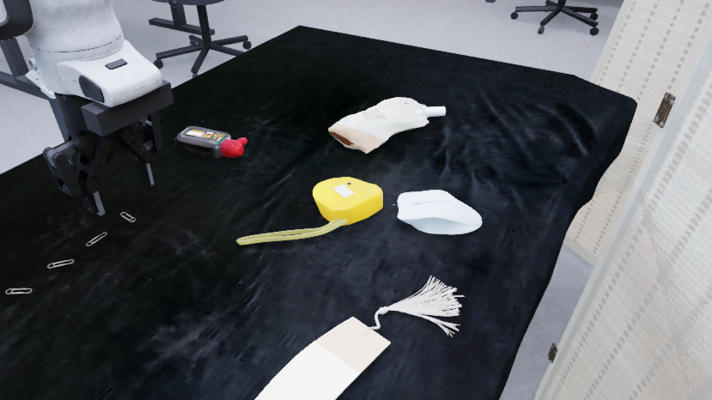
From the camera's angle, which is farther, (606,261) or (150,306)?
(606,261)

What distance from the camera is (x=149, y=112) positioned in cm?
50.7

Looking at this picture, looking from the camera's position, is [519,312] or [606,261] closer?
[519,312]

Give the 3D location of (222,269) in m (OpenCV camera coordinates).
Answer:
(-0.157, 0.081, 0.563)

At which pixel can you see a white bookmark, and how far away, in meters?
(291, 391), 0.439 meters

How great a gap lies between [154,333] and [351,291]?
209mm

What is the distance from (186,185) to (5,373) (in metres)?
0.32

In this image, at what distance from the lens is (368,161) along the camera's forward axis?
75.0 cm

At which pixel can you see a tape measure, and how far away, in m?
(338, 208), 0.605 m

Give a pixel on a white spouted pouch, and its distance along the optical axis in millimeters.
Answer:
[364,130], 767 millimeters

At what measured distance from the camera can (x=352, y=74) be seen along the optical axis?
101.9 centimetres

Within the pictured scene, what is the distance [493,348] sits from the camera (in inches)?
19.12

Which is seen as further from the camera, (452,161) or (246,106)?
(246,106)

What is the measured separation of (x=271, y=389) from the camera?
0.44 meters

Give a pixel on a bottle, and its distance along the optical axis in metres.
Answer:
(200, 143), 0.733 metres

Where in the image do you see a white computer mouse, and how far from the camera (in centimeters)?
[411, 208], 61.9 centimeters

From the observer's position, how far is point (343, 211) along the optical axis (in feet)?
1.99

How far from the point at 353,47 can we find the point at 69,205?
0.73 m

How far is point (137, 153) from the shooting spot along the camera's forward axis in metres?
0.59

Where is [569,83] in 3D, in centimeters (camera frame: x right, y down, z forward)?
(43.3, -23.7, 98.9)

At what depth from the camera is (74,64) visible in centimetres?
45.4

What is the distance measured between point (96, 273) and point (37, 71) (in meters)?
0.66
